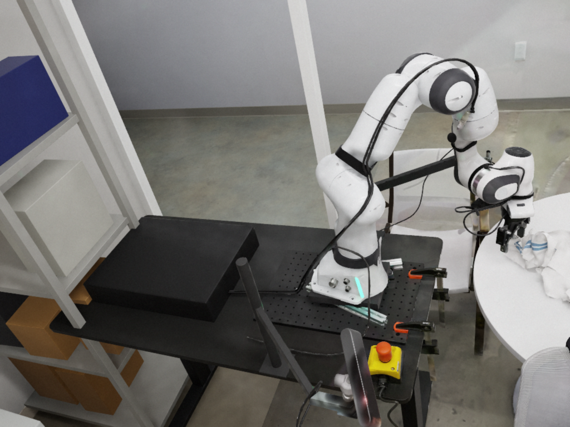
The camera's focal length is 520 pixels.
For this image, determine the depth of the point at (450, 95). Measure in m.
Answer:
About 1.15 meters.
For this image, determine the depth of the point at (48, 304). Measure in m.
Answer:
About 1.95 meters.
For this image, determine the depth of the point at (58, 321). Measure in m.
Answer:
About 1.74 meters.
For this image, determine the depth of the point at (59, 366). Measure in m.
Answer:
About 1.98 meters.
